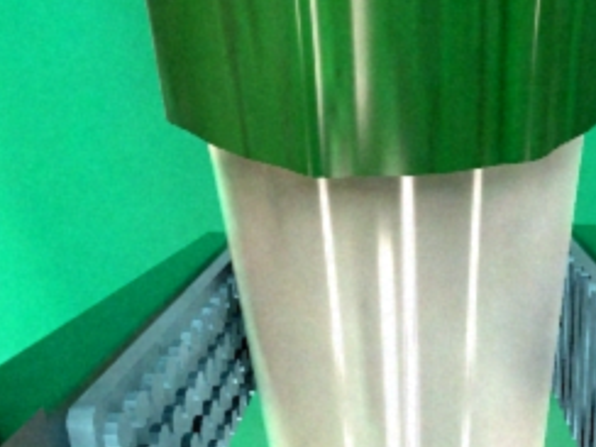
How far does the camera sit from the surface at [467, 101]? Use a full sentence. The z-distance from the camera to the surface at [467, 101] is 2.5 inches.
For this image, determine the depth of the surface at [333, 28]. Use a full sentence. From where the picture was taken, the surface at [333, 28] is about 2.4 inches away.
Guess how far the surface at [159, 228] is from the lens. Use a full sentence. The camera sees the surface at [159, 228] at a depth of 5.9 inches.
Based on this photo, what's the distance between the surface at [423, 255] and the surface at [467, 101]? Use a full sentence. The segment joining the surface at [423, 255] and the surface at [467, 101] has a length of 0.7 inches.
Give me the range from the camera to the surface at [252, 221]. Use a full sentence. From the viewpoint of this photo, the surface at [252, 221] is 3.2 inches away.
